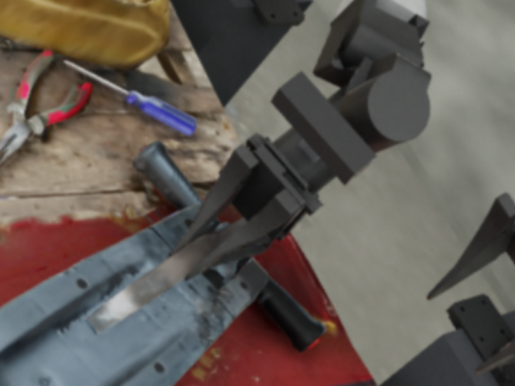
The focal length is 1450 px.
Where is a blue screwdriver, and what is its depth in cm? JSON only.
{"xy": [182, 118], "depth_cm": 151.9}
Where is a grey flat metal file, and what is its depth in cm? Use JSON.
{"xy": [155, 283], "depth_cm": 120.9}
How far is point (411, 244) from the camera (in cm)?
295.6
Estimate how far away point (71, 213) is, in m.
1.40
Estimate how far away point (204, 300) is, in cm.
128.8
